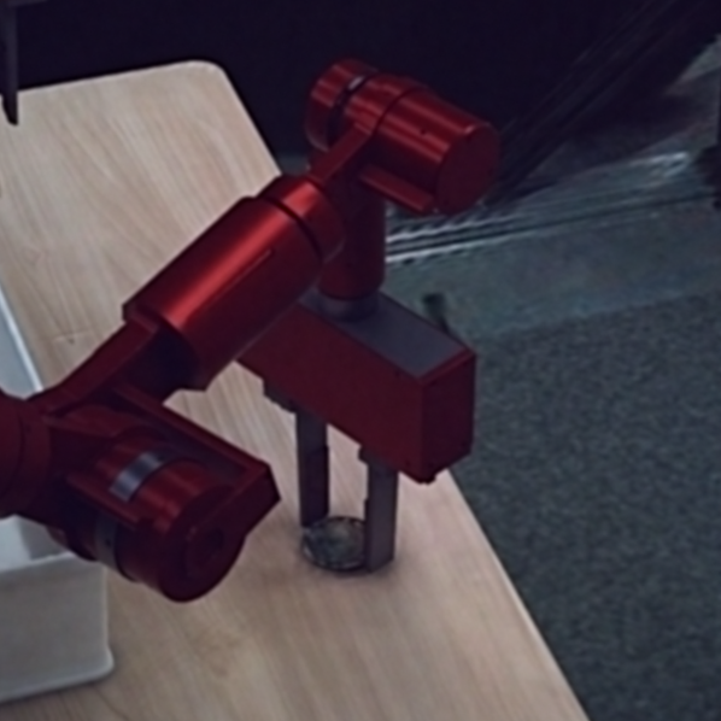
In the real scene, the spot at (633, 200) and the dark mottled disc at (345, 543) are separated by 145 cm, point to point.
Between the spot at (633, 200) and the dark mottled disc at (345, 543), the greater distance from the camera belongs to the spot at (633, 200).
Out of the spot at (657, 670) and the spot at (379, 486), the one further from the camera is the spot at (657, 670).
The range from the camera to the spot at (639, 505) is 289 cm.
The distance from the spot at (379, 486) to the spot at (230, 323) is 26 cm.
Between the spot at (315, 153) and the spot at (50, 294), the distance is 42 cm.
